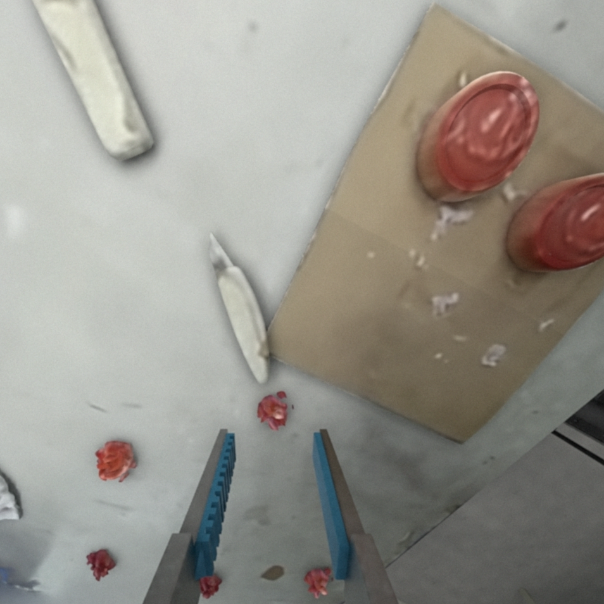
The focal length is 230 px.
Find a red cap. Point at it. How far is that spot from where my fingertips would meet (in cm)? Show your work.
Where the fingertips would meet: at (273, 447), depth: about 11.7 cm
Red cap: at (470, 155), depth: about 9.5 cm
Forward = object depth - fingertip depth = 9.5 - 11.7 = -2.2 cm
Right of the fingertips: about 8.0 cm
Down from the fingertips: about -12.8 cm
Total distance = sqrt(forward^2 + right^2 + down^2) = sqrt((-2.2)^2 + 8.0^2 + (-12.8)^2) = 15.3 cm
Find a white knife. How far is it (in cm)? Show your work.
Pixel: (99, 65)
Edge pixels: (56, 49), (105, 26)
Apparent size = sqrt((105 - 56)^2 + (49 - 26)^2) = 54 px
Real size: about 2.1 cm
Depth = focal length * real size / apparent size = 230 * 2.1 / 54 = 8.9 cm
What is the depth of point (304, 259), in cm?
12.0
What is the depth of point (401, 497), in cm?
17.0
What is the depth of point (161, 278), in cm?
12.6
